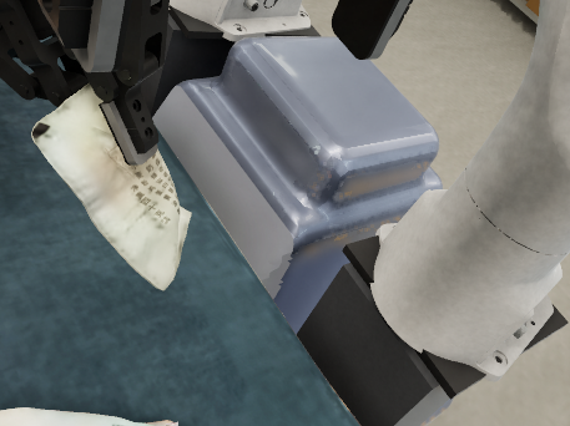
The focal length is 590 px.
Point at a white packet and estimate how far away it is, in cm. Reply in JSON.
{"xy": [147, 246], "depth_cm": 33.8}
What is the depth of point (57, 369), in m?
0.380
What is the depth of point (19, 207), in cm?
44.5
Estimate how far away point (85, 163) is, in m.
0.301
